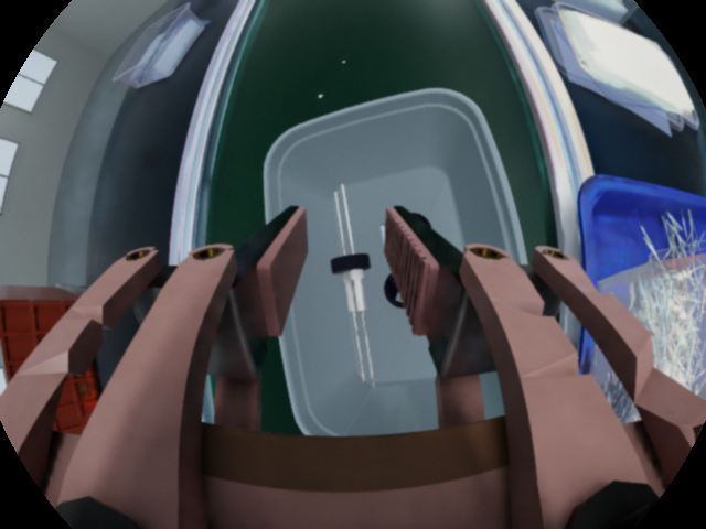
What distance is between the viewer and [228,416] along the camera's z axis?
0.134 feet

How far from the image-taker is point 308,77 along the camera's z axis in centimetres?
21.6

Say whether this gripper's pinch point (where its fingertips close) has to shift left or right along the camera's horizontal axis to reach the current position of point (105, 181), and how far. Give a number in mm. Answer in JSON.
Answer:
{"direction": "left", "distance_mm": 461}

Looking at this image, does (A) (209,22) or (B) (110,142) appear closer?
(A) (209,22)

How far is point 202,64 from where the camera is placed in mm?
267

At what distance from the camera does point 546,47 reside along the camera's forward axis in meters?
0.146

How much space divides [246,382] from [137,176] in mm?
402

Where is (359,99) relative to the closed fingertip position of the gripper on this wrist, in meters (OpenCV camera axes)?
(0.008, -0.128, 0.091)

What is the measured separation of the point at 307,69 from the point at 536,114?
217 mm

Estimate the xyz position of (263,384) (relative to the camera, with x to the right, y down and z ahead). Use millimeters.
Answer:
(-78, 104, 206)

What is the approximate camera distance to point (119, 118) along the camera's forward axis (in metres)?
0.345

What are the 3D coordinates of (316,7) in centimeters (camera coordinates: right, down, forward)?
(-4.8, -33.3, 22.7)

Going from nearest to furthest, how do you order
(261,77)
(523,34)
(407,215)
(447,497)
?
1. (447,497)
2. (407,215)
3. (523,34)
4. (261,77)

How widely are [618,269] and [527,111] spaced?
14.1 centimetres

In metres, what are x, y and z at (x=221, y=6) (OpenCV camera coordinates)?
(-0.253, -0.497, 0.290)

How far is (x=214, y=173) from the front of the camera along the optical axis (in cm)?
23.8

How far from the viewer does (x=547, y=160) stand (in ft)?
0.493

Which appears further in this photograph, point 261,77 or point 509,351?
point 261,77

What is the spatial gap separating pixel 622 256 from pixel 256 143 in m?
0.322

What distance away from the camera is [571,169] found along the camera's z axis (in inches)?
5.68

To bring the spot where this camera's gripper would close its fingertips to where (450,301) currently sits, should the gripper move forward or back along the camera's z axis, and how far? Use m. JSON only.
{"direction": "back", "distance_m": 0.061}

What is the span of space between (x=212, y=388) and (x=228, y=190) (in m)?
0.198

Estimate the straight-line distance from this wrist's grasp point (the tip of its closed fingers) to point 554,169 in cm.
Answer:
16.1

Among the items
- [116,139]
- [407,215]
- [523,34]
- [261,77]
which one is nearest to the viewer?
[407,215]

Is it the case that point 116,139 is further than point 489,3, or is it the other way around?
point 116,139

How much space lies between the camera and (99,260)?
0.307 meters

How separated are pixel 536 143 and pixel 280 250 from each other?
0.206 meters
